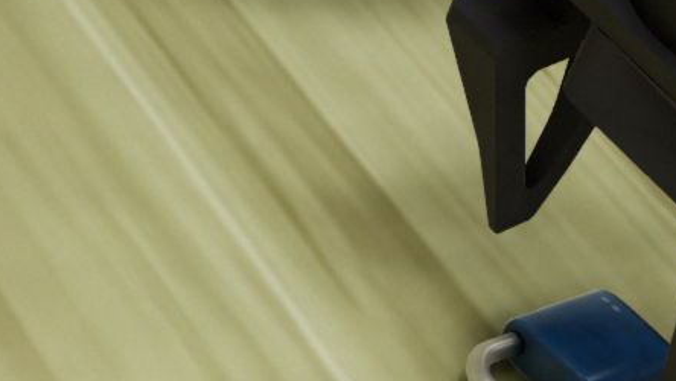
The depth of the blue padlock @ (628, 358) is 666 mm.
The point at (146, 224) appears at a camera distance of 670 mm.
From the lens, the point at (544, 107) is about 781 mm away.
